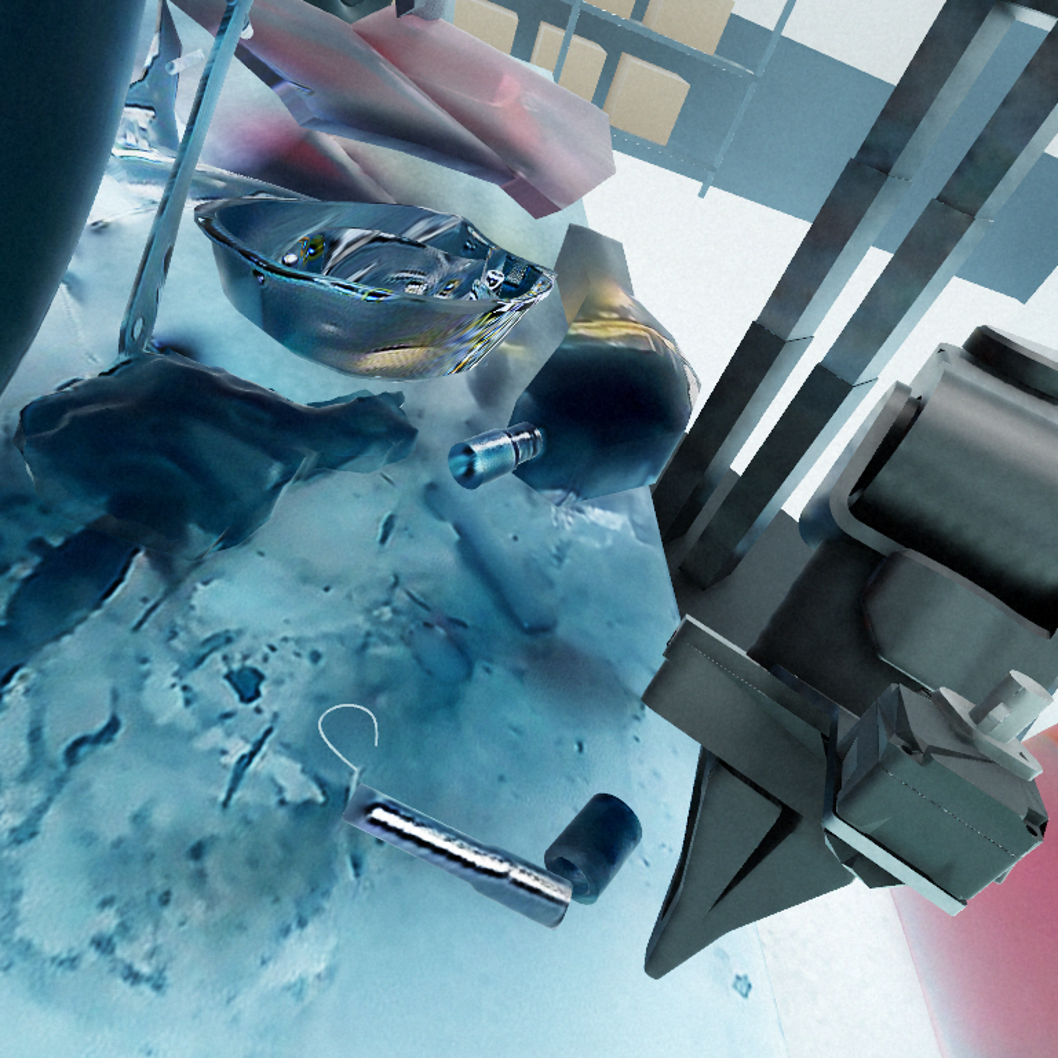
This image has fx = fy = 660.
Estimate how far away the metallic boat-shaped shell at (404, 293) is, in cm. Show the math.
Physical size ≈ 20.0 cm
Opposite edges: (219, 277), (534, 305)
Size in the image = √((534 - 219)² + (305 - 277)²) = 316 px
Depth = focal length × physical size / size in the image = 660 × 20.0 / 316 = 41.8 cm
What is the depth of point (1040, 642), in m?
0.173
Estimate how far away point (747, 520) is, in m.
0.872
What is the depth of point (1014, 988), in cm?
78.3
